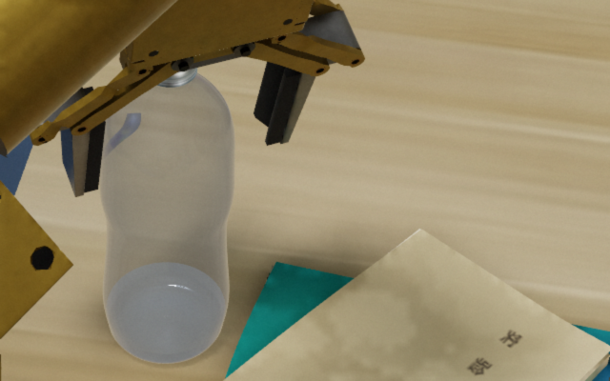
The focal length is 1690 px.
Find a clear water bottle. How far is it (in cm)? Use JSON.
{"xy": [160, 279], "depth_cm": 88.3}
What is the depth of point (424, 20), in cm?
115.8
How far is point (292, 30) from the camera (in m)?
0.75
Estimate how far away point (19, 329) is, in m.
0.95
